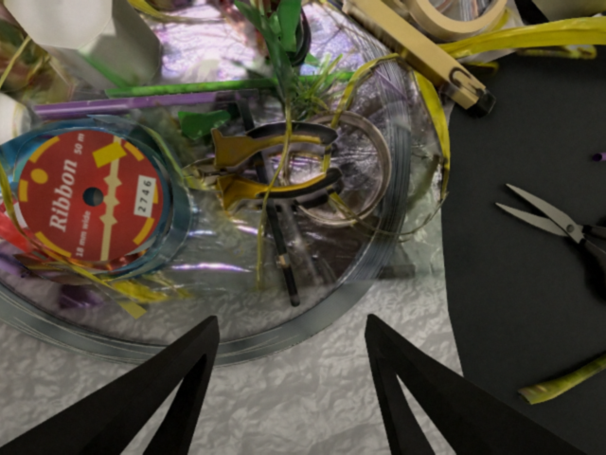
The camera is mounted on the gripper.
depth check: the ribbon spool near <104, 175> vs the purple straw near <168, 100>, which is farther
Reply in plain English. Comparing how far the ribbon spool near <104, 175> and the purple straw near <168, 100> are from the camera, the farther is the purple straw.
depth check: the surface at <580, 425> vs the tan utility knife near <414, 48>, which is farther
Reply in plain English. Comparing how far the surface at <580, 425> and the tan utility knife near <414, 48> are from the camera, the farther is the surface at <580, 425>.
depth check: the surface at <521, 164> vs the blue ribbon near <24, 150>, which is farther
Reply in plain English. Comparing how far the surface at <521, 164> and the blue ribbon near <24, 150> are from the camera, the farther is the surface at <521, 164>.
What's the distance from my viewpoint to the tape ring near <321, 118> in m? Reply in plain English. The camera's distance to the tape ring near <321, 118> comes out to 0.17 metres.
How far is the surface at <460, 254> from where the picture was taken in m? Reply in plain English. The distance between the lens and the surface at <460, 254> is 0.19 metres.
what depth is the surface at <100, 175> at
(Unit: m) Reply in plain English. The depth of the surface at <100, 175> is 0.14 metres.
